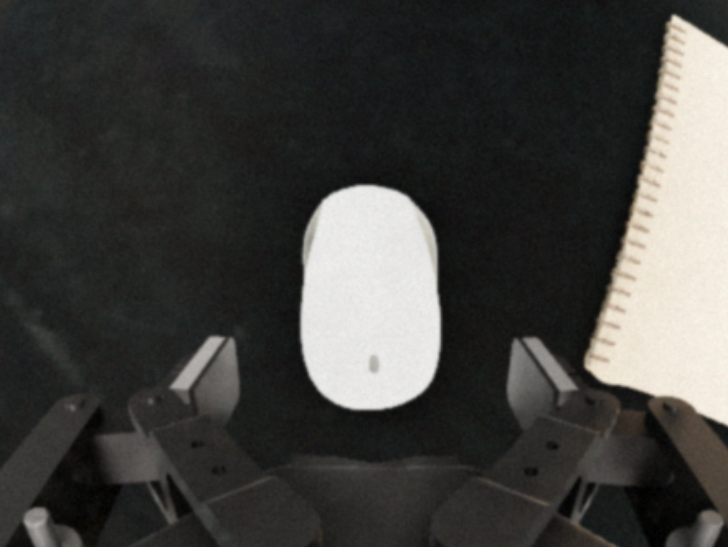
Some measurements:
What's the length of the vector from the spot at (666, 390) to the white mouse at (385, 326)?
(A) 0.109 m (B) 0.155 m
B
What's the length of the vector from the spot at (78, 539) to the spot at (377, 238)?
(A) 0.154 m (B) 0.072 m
A
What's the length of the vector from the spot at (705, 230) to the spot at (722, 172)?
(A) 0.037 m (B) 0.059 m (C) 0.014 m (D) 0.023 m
A
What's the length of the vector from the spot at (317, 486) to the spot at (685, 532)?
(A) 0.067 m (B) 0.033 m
A
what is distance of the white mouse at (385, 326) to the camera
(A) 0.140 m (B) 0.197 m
B
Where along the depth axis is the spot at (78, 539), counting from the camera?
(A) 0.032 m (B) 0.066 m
B
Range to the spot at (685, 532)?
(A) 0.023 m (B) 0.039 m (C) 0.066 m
C
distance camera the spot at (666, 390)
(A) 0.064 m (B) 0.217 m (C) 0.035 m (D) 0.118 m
B
